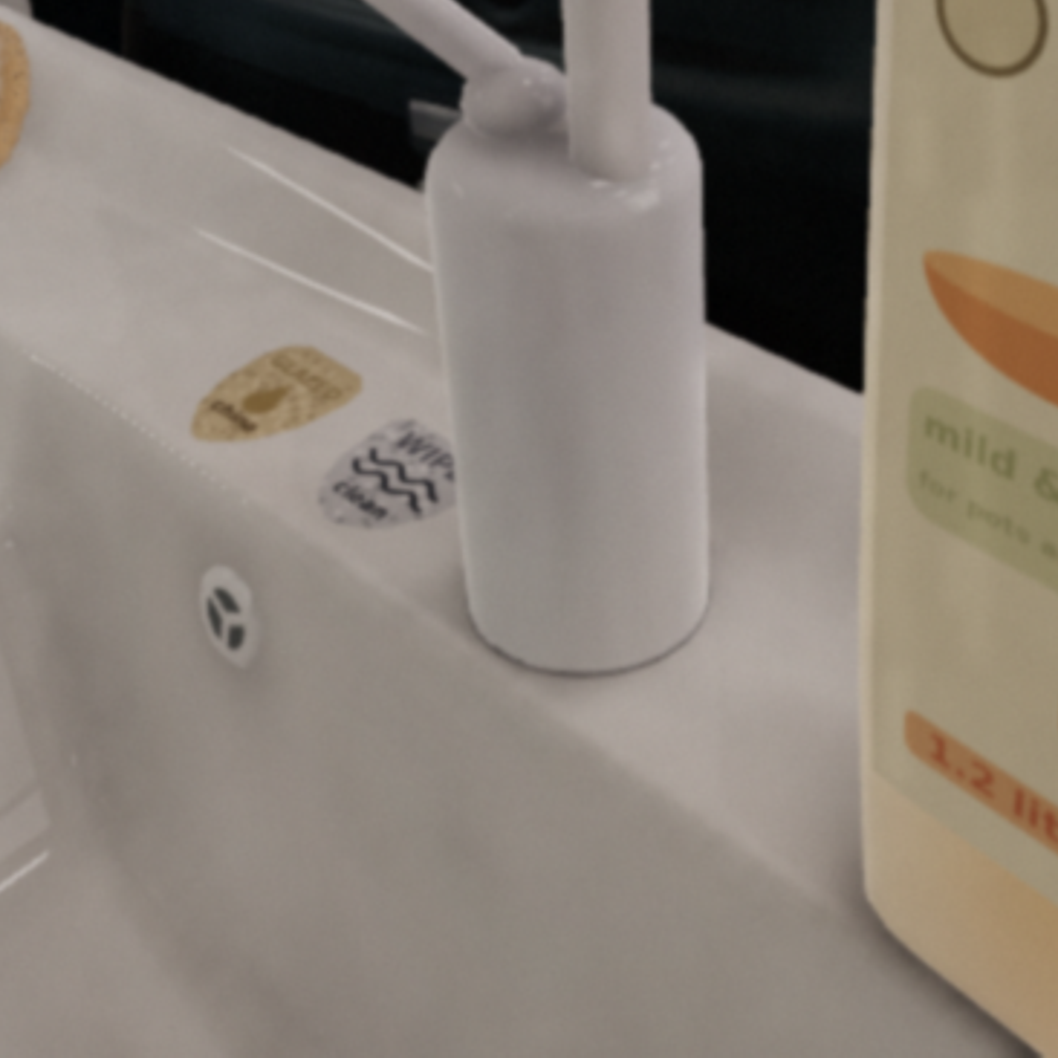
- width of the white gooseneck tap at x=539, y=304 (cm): 5
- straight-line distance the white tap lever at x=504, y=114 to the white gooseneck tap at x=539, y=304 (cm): 4
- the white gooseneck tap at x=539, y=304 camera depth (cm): 34
